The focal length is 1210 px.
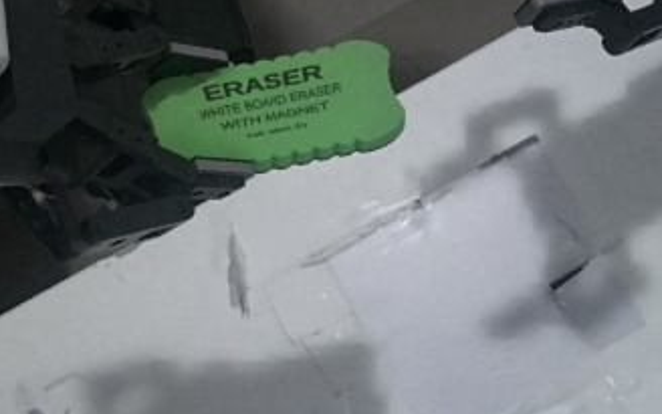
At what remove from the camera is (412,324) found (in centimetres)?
84.2

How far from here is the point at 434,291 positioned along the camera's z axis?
0.848m

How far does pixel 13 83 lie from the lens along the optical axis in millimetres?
401

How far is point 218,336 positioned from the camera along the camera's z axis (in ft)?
2.770

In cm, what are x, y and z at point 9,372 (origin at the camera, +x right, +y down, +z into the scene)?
(-22.8, 11.7, 84.2)

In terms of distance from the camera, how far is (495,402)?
82.6 cm

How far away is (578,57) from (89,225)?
1.655 feet

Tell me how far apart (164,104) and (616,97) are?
41.8 centimetres

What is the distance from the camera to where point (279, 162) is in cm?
57.9

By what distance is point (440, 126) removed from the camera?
0.881 m

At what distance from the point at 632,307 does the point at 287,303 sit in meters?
0.234

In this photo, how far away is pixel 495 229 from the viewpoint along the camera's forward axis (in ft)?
2.817

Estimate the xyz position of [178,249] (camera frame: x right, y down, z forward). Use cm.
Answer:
(-11.0, 3.0, 86.2)

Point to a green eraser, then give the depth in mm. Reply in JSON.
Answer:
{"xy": [311, 89], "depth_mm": 585}
